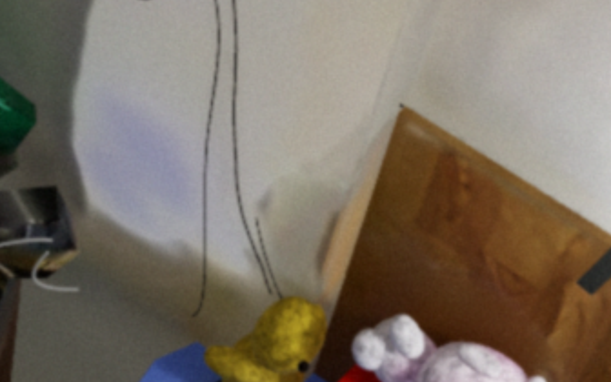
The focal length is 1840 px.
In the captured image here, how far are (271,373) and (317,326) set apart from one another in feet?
0.334

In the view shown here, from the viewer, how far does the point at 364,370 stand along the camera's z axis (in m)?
2.181

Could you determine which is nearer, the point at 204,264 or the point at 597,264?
the point at 597,264

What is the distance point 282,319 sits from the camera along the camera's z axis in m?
2.183

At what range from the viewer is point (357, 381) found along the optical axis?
7.117 feet

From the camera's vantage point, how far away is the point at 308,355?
2202 millimetres

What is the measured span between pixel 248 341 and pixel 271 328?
88 mm

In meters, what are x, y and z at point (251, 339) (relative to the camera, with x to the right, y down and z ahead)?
(-0.065, 0.181, 2.243)

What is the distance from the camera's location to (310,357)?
7.244 feet

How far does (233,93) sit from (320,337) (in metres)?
0.333

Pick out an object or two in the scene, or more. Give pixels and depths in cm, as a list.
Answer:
- soft toy [290,324]: 217.9 cm

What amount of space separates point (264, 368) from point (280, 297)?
9.3 centimetres

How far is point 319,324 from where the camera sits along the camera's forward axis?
7.185 feet

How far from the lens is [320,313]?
219.7cm

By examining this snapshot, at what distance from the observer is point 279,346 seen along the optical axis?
2190 mm

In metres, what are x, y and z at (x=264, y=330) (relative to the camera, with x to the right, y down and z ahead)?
(-0.049, 0.166, 2.200)

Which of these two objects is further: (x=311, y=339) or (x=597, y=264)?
(x=311, y=339)
